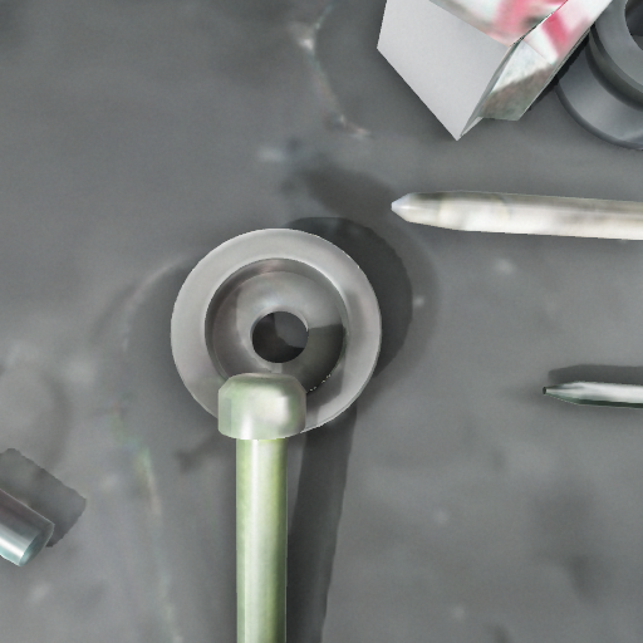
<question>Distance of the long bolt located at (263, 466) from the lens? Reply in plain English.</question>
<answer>It's 9.8 centimetres away.</answer>
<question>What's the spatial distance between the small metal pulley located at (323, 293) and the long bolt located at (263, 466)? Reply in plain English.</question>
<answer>I get 5.1 centimetres.</answer>
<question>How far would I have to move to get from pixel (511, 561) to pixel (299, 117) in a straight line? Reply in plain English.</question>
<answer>Around 14.4 centimetres.</answer>
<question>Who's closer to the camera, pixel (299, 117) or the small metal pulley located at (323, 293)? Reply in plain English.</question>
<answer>It's the small metal pulley located at (323, 293).</answer>
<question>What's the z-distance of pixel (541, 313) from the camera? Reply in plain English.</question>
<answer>Close to 14.1 centimetres.</answer>
